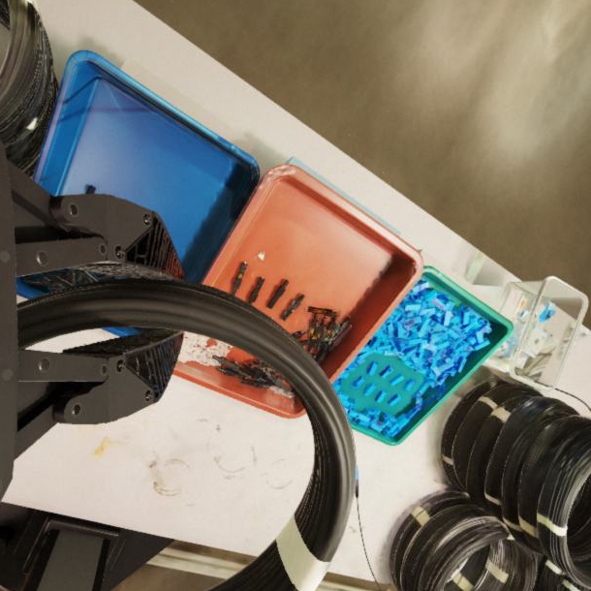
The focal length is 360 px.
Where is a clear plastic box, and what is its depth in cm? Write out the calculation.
Pixel: (541, 342)
Opposite edges: (514, 378), (554, 276)
Span in the image = sqrt((554 - 514)^2 + (378 - 276)^2) = 110 px
Real span: about 18.3 cm
Depth = focal length * real span / span in the image = 360 * 18.3 / 110 = 59.9 cm
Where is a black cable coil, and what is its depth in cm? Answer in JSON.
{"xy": [520, 582], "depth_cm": 74.6}
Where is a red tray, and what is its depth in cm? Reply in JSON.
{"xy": [336, 276], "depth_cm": 55.6}
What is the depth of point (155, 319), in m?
0.159
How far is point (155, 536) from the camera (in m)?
1.053
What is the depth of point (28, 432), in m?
0.098
